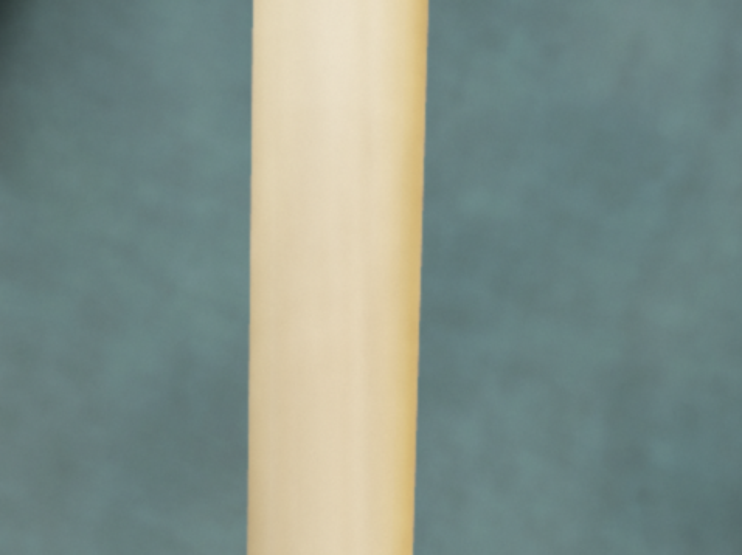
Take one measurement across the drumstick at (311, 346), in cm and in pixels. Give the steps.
Real size ≈ 1.5 cm
Edge pixels: (250, 346), (419, 348)
Apparent size = √((419 - 250)² + (348 - 346)²) = 169 px
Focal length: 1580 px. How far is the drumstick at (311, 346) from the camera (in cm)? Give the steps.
Distance from the camera = focal length × real size / apparent size = 1580 × 1.5 / 169 = 14.0 cm
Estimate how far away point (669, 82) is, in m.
0.275
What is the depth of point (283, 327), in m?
0.137
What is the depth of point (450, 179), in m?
0.278
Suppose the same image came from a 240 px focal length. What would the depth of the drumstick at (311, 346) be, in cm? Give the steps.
Distance from the camera = focal length × real size / apparent size = 240 × 1.5 / 169 = 2.1 cm
